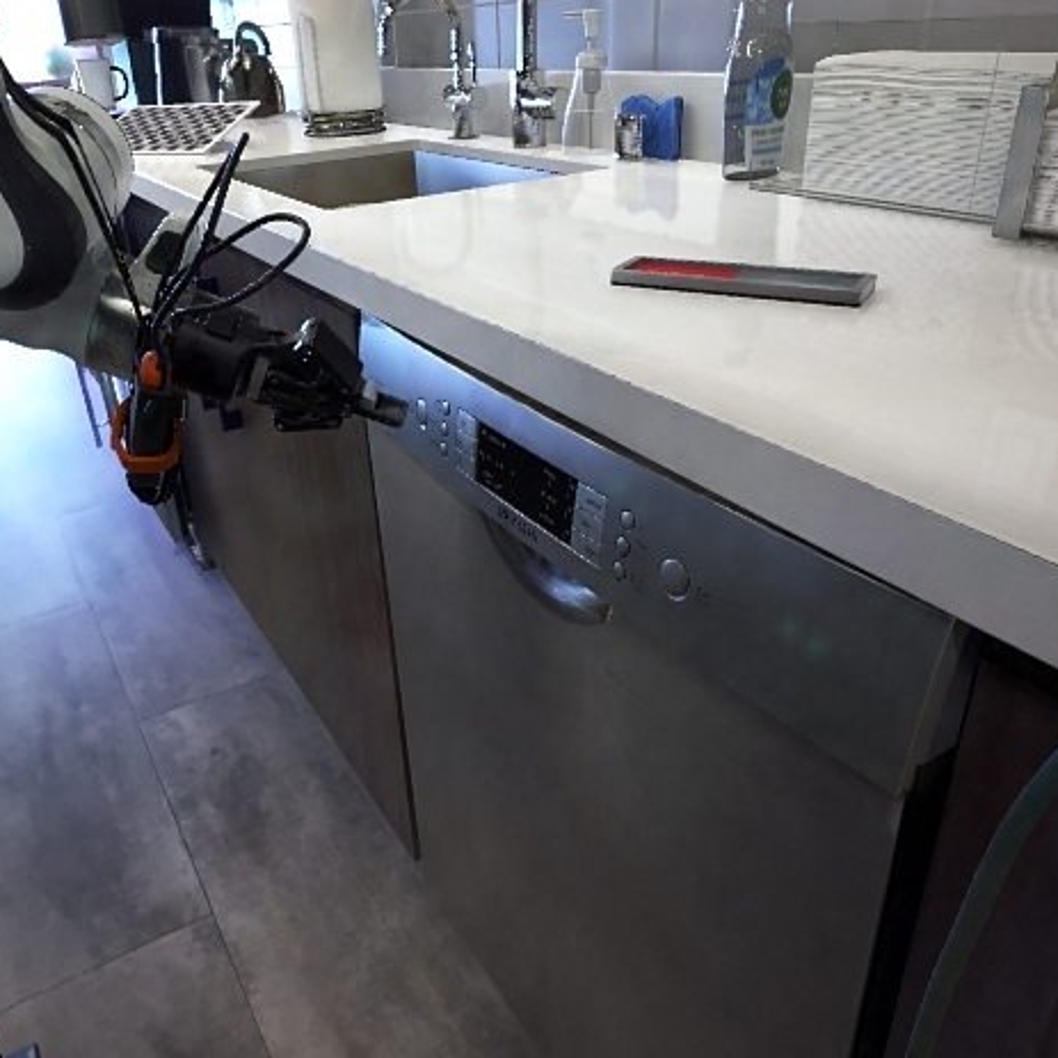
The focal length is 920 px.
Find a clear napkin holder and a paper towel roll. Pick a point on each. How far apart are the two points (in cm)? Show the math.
Clear napkin holder: at (848, 142), depth ≈ 88.2 cm
Paper towel roll: at (327, 33), depth ≈ 166.3 cm
Gap in the image plane ≈ 79.7 cm
Depth gap = 166.3 − 88.2 = 78.1 cm
Distance = √(gap in the image plane² + depth gap²) = √(79.7² + 78.1²) = 111.6 cm
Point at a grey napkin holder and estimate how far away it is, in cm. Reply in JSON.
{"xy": [1034, 99], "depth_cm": 68.4}
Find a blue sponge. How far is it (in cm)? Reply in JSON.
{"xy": [666, 149], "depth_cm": 122.5}
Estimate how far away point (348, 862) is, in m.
1.301
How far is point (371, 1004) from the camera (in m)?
1.110
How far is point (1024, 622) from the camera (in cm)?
33.8
